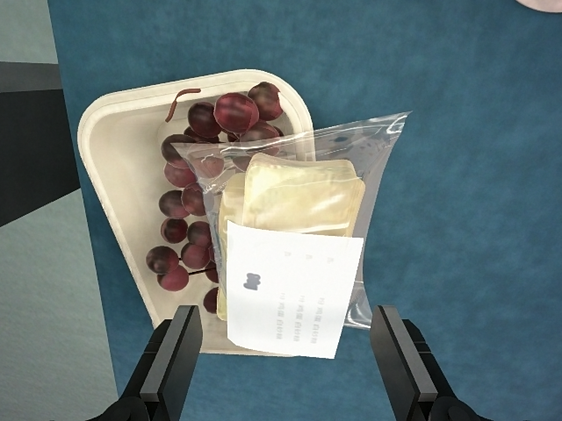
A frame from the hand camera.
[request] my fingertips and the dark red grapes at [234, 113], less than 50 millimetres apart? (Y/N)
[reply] N.
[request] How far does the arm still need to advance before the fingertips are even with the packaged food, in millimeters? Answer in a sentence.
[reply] In the gripper's forward direction, the gap from the tips to the packaged food measures 6 millimetres.
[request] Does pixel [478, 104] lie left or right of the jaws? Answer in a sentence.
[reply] Relative to my fingers, pixel [478, 104] is on my right.
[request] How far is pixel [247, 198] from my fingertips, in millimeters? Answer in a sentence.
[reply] Measured from the fingertips, pixel [247, 198] is 54 millimetres away.
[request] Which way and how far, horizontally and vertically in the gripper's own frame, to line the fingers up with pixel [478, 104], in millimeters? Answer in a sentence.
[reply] To center pixel [478, 104] on the tool axis, the gripper moves 117 millimetres right and 77 millimetres up.
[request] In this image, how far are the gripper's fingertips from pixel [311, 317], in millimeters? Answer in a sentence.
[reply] Measured at the fingertips, my distance to pixel [311, 317] is 16 millimetres.
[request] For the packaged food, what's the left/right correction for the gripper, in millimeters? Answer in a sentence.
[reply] Seen from the wrist camera, the packaged food is offset from the fingertips by 5 millimetres right.
